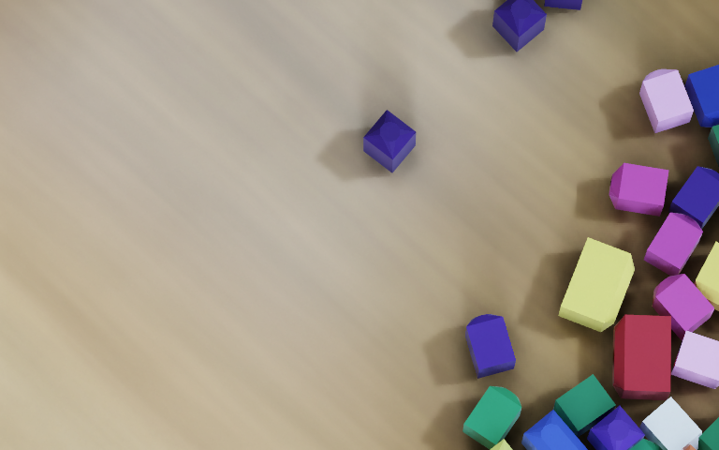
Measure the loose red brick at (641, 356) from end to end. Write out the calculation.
Real size ≈ 1.8 cm
Edge pixels: (640, 399), (643, 315)
Size in pixels = √((643 - 640)² + (399 - 315)²) = 84 px
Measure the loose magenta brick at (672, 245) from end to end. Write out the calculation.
Real size ≈ 1.3 cm
Edge pixels: (658, 269), (690, 217)
Size in pixels = √((690 - 658)² + (269 - 217)²) = 61 px
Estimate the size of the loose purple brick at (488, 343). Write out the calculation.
Real size ≈ 1.3 cm
Edge pixels: (480, 315), (497, 372)
Size in pixels = √((497 - 480)² + (372 - 315)²) = 59 px
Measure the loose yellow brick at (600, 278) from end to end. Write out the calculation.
Real size ≈ 1.7 cm
Edge pixels: (583, 325), (613, 247)
Size in pixels = √((613 - 583)² + (325 - 247)²) = 84 px
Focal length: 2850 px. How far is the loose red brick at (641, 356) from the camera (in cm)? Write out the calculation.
Distance = focal length × real size / size in pixels = 2850 × 1.8 / 84 = 61.1 cm
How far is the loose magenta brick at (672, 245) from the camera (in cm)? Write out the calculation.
Distance = focal length × real size / size in pixels = 2850 × 1.3 / 61 = 60.7 cm
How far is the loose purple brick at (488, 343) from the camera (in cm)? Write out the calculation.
Distance = focal length × real size / size in pixels = 2850 × 1.3 / 59 = 62.8 cm
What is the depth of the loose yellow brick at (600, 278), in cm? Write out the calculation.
Distance = focal length × real size / size in pixels = 2850 × 1.7 / 84 = 57.7 cm
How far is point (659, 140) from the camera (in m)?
0.614
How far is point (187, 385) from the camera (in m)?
0.600
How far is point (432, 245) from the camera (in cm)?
60.8
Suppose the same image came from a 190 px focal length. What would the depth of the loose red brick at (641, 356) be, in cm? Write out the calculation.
Distance = focal length × real size / size in pixels = 190 × 1.8 / 84 = 4.1 cm
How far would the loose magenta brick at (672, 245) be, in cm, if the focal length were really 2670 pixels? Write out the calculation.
Distance = focal length × real size / size in pixels = 2670 × 1.3 / 61 = 56.9 cm
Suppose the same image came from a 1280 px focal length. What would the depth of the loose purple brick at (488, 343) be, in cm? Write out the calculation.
Distance = focal length × real size / size in pixels = 1280 × 1.3 / 59 = 28.2 cm
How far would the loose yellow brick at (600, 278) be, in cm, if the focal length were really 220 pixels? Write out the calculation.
Distance = focal length × real size / size in pixels = 220 × 1.7 / 84 = 4.5 cm
